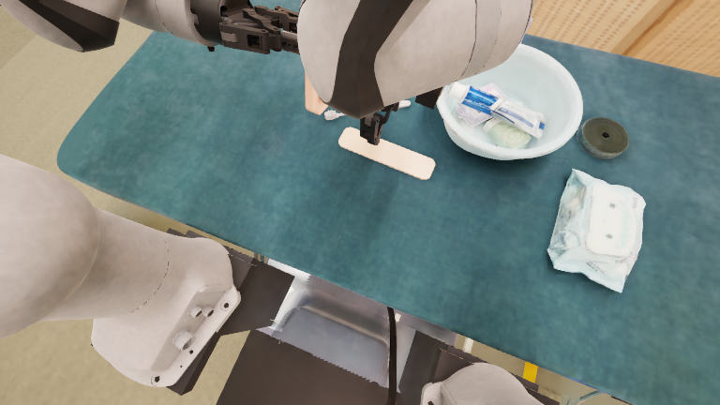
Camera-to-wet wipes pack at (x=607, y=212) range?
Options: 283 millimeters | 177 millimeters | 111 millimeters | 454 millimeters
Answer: 454 millimeters
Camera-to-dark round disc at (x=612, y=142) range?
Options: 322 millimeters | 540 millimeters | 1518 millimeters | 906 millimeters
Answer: 540 millimeters
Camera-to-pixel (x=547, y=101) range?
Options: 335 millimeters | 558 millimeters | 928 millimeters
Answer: 558 millimeters
